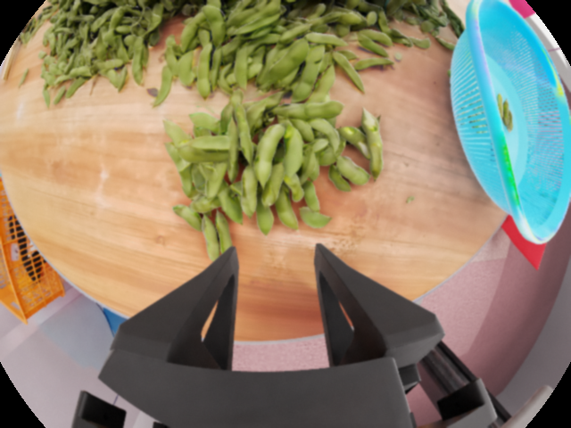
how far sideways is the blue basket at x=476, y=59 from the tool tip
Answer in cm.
Right 14.6 centimetres
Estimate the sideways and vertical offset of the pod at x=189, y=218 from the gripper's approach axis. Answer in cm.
Left 7.1 centimetres, down 1.3 centimetres
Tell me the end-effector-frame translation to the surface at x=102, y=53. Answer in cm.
Left 17.5 centimetres, up 15.4 centimetres, forward 11.1 centimetres
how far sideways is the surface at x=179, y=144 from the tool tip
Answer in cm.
Left 7.7 centimetres
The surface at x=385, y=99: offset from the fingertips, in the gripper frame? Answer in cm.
Right 10.5 centimetres, up 8.1 centimetres, forward 11.2 centimetres
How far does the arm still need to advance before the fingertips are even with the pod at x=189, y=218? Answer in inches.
2.3 inches
